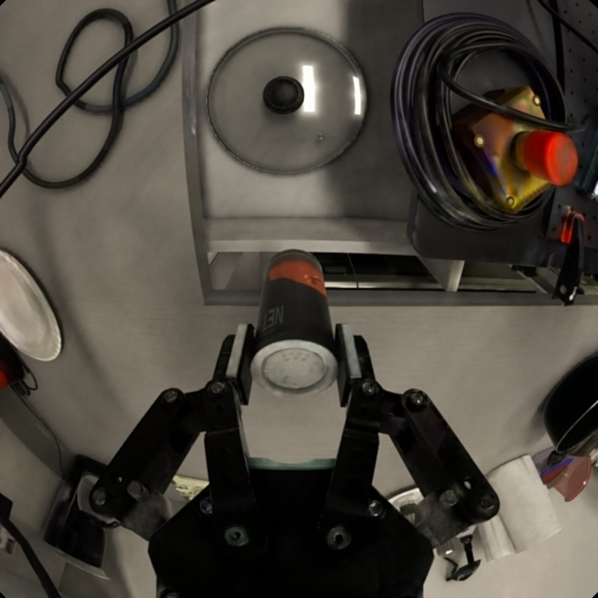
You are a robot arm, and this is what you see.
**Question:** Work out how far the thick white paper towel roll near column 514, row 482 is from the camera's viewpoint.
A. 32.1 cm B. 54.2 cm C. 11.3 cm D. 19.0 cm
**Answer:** B

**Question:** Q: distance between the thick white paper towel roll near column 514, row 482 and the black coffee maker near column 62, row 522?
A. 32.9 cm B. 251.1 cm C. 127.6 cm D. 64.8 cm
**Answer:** C

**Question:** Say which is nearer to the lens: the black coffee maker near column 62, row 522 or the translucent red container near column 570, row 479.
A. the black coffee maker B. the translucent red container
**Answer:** A

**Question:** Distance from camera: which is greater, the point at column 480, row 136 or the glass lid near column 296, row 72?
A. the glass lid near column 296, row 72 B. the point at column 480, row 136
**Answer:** A

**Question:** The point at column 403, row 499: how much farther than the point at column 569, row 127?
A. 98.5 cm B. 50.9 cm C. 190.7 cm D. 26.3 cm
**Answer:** B

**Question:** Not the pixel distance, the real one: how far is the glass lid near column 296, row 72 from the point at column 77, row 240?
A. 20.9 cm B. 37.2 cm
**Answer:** B

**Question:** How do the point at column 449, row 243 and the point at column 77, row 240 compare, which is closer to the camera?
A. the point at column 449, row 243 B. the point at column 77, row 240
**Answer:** A

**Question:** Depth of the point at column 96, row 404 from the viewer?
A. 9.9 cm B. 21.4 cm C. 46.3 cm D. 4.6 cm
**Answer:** C

